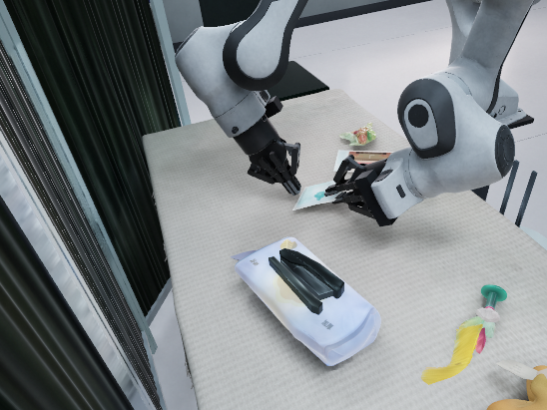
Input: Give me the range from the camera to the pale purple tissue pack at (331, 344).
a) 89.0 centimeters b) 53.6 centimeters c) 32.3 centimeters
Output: b
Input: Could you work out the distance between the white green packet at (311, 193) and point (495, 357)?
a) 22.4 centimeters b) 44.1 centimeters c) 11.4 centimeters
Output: b
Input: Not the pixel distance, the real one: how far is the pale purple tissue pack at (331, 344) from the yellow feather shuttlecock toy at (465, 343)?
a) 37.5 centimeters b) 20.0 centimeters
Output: b
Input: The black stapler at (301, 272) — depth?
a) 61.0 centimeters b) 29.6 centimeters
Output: a
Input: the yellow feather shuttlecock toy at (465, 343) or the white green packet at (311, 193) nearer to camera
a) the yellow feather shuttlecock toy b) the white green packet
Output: a
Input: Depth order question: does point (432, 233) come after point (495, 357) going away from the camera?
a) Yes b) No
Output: a
